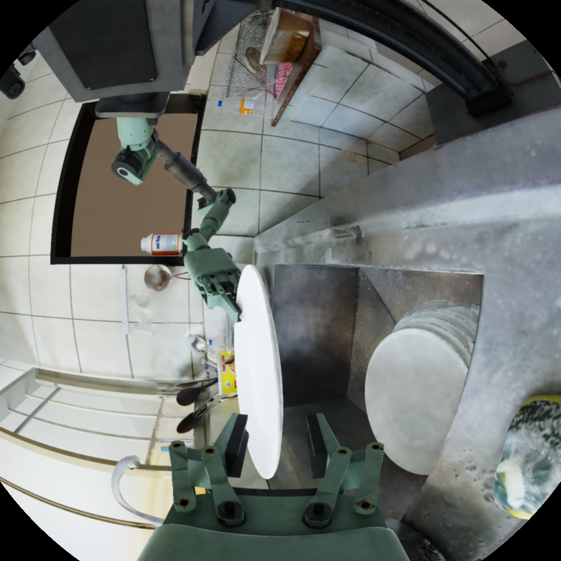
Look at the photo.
- depth of the white container at [174, 245] (millimetres): 956
- nearer to lens (the tub at [291, 40] / the water bottle at [243, 107]): tub
- nearer item, the white plate at [262, 337] vs the drinking glasses at [143, 326]: white plate
- the spot at [492, 124] depth value (millimetres): 395
- the tap spout at [121, 466] observed depth (millimetres): 229
- depth at the spot at [377, 203] (millimetres): 241
- the spot at [380, 282] depth from viewpoint (millimetres): 689
